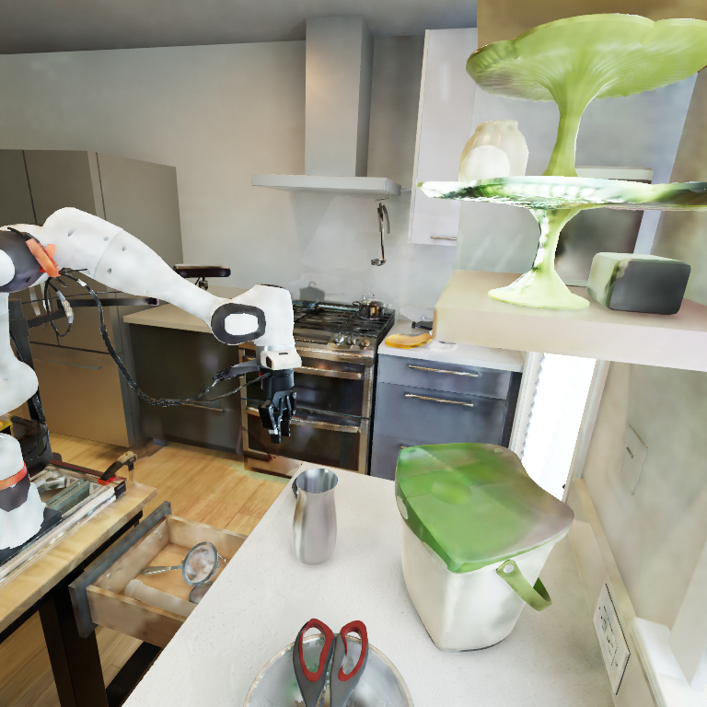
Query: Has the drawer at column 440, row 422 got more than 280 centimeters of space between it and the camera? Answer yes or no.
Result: no
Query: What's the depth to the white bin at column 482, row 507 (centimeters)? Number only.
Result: 59.7
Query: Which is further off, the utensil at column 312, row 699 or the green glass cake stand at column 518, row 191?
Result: utensil
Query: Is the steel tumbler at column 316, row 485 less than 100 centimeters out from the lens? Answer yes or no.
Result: yes
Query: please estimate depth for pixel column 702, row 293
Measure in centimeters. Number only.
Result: 52.5
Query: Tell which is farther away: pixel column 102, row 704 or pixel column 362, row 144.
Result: pixel column 362, row 144
